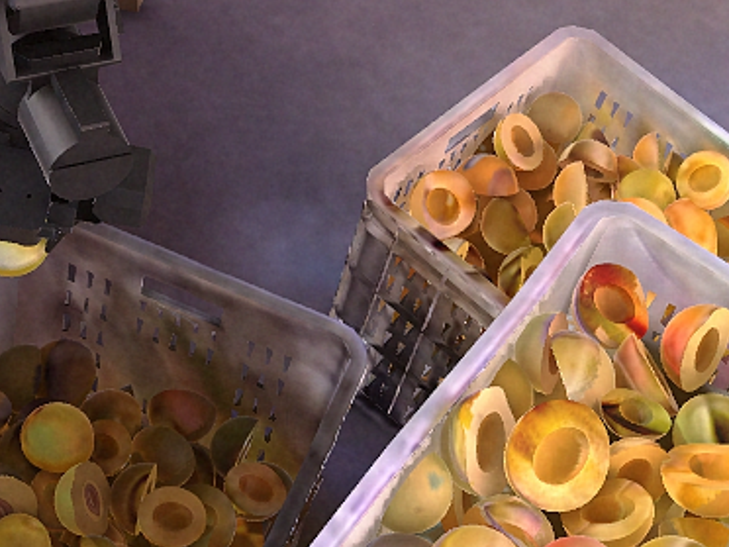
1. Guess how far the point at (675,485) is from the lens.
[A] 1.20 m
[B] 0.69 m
A
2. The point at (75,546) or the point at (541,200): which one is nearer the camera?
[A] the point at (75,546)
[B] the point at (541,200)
A
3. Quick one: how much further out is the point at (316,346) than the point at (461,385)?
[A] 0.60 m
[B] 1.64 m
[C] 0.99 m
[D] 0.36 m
D
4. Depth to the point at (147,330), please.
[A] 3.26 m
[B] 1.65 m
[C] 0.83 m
B
